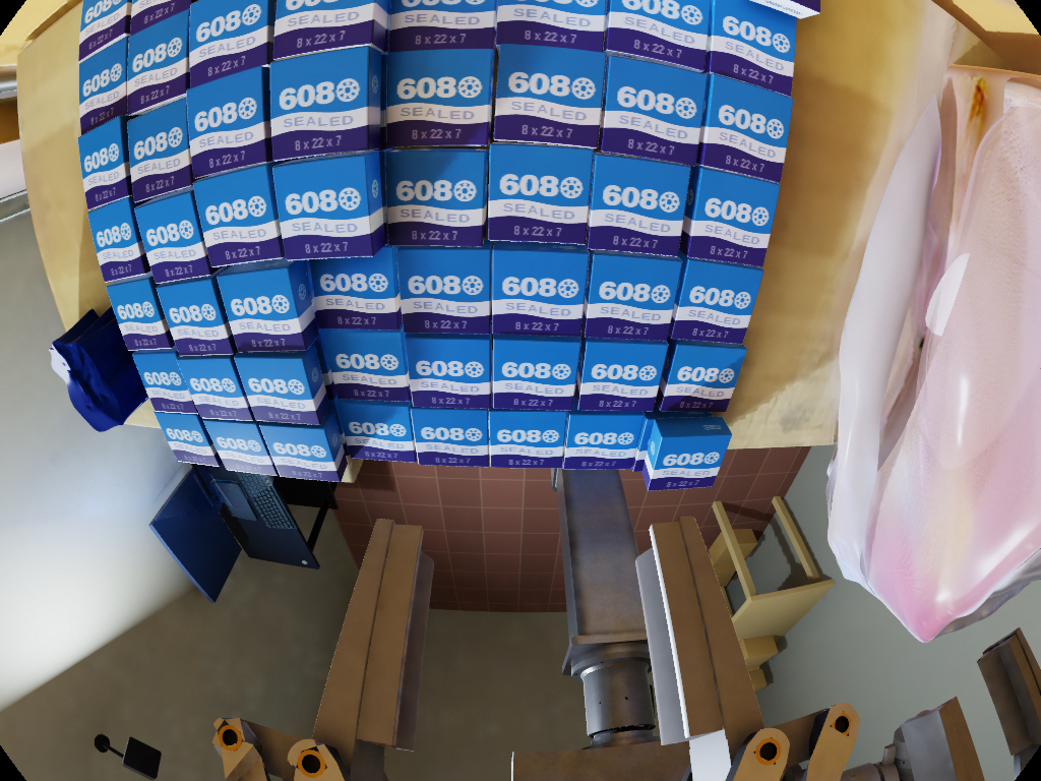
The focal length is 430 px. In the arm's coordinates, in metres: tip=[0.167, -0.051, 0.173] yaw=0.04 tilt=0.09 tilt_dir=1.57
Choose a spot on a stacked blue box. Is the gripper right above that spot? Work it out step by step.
Stacked blue box: at (210, 379)
Spot straight below the gripper: (530, 377)
Error right in the picture ≈ -0.146 m
Error up in the picture ≈ 0.011 m
Picture right, in the arm's axes = (cos(yaw), sin(yaw)) = (cos(0.04), sin(0.04)) = (0.999, 0.040)
Picture up, in the arm's axes = (-sin(yaw), cos(yaw)) = (-0.040, 0.999)
Move = error right × picture right + error up × picture up = -0.146 × (0.999, 0.040) + 0.011 × (-0.040, 0.999) = (-0.146, 0.005) m
New position = tip + move = (0.167, -0.051) + (-0.146, 0.005) = (0.021, -0.046) m
Length of the move = √((-0.146)² + 0.005²) = 0.146 m
Lined up (within 0.02 m)? 0.146 ≥ 0.02, so no
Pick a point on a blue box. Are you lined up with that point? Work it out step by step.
Blue box: at (694, 443)
Spot straight below the gripper: (530, 377)
Error right in the picture ≈ 0.076 m
Error up in the picture ≈ -0.026 m
Picture right, in the arm's axes = (cos(yaw), sin(yaw)) = (cos(0.04), sin(0.04)) = (0.999, 0.040)
Picture up, in the arm's axes = (-sin(yaw), cos(yaw)) = (-0.040, 0.999)
Move = error right × picture right + error up × picture up = 0.076 × (0.999, 0.040) + (-0.026) × (-0.040, 0.999) = (0.077, -0.023) m
New position = tip + move = (0.167, -0.051) + (0.077, -0.023) = (0.244, -0.074) m
Length of the move = √(0.077² + (-0.023)²) = 0.080 m
Lined up (within 0.02 m)? 0.080 ≥ 0.02, so no
